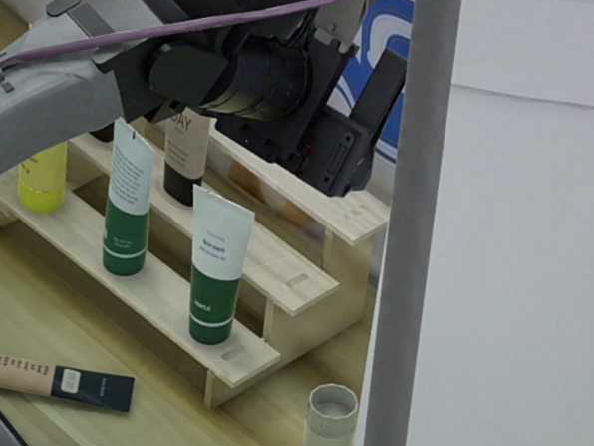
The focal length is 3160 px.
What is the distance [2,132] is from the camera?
1.853m

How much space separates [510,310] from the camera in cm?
161.9

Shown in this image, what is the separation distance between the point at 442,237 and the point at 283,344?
837 mm

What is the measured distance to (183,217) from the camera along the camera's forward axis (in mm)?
2373

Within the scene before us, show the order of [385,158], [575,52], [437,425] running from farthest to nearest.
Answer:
[385,158] → [437,425] → [575,52]

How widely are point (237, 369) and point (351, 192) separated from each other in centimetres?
16.0

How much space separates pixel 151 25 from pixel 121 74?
34mm

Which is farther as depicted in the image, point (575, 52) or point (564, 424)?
point (564, 424)

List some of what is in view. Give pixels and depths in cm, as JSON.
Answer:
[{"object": "foundation tube", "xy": [35, 380], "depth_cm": 231.8}, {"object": "white container", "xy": [327, 439], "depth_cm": 219.4}]

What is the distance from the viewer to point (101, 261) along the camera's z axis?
2384 mm

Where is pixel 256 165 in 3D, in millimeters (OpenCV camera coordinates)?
(-30, -43, 2366)

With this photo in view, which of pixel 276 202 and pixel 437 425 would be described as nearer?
pixel 437 425

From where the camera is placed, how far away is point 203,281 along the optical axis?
2.291m

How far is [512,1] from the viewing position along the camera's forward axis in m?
1.450

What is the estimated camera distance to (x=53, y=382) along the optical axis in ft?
7.609

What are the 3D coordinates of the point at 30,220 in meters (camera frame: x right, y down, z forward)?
(-0.203, -0.002, 2.412)

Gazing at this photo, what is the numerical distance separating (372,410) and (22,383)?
2.927 ft

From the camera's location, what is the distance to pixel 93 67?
1859 mm
